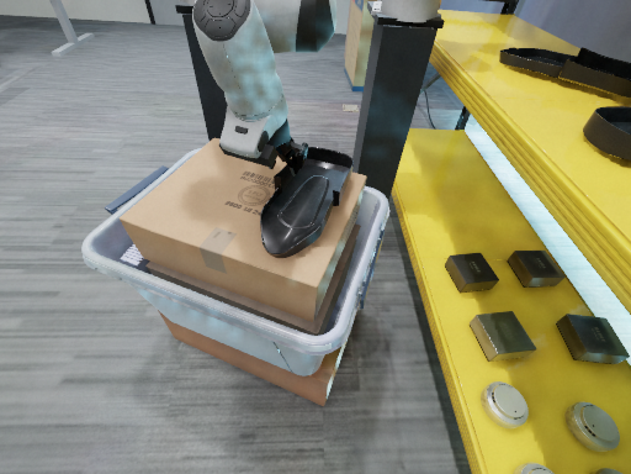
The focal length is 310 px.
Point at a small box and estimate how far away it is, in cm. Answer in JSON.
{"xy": [496, 330], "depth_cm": 82.0}
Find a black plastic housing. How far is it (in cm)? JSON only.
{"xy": [303, 200], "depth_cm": 66.6}
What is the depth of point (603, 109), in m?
0.552
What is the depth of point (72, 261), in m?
1.252
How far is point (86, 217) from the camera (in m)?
1.424
